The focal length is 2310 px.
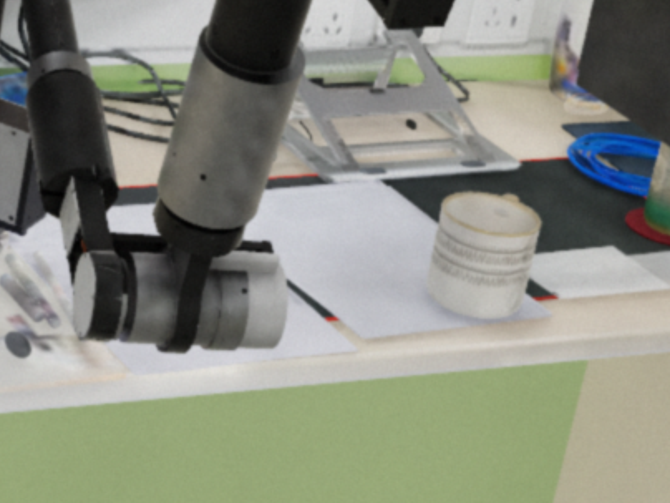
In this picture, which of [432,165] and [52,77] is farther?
[432,165]

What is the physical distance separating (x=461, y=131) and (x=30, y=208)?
687mm

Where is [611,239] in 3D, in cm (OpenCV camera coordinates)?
(26.2, -1.1, 221.0)

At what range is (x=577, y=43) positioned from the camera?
8.218 ft

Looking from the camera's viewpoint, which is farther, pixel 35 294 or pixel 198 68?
pixel 35 294

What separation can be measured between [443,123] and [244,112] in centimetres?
103.4

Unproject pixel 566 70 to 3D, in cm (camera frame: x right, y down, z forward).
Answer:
(25.1, -19.6, 252.5)

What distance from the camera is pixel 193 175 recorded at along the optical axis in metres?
1.418

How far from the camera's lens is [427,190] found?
2.245m

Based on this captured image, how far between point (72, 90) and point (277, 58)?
258 mm

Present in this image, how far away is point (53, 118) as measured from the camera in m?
1.571

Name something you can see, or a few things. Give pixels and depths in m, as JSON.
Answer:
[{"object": "grey metal laptop stand", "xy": [350, 102], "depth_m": 2.318}, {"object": "patterned cup", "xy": [481, 274], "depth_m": 1.972}, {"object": "black desk mat", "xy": [561, 208], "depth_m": 2.261}]

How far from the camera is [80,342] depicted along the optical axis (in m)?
1.828

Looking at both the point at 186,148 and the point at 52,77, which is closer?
the point at 186,148

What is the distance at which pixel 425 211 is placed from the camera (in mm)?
2196

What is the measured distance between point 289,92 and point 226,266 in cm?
16.1

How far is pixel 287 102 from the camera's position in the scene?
139.5 cm

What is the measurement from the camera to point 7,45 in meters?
2.226
